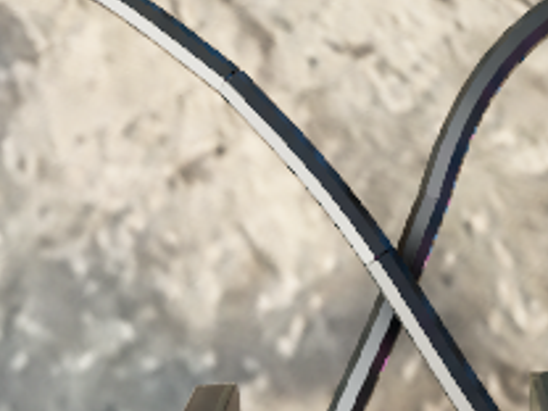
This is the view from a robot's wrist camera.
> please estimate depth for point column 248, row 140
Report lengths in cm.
~28.6 centimetres
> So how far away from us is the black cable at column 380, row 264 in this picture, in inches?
~8.6 inches
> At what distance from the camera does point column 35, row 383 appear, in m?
~0.264 metres
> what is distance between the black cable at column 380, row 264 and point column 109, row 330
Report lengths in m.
~0.084 metres
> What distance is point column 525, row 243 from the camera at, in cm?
~27.3 centimetres
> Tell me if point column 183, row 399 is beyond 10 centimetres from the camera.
Yes
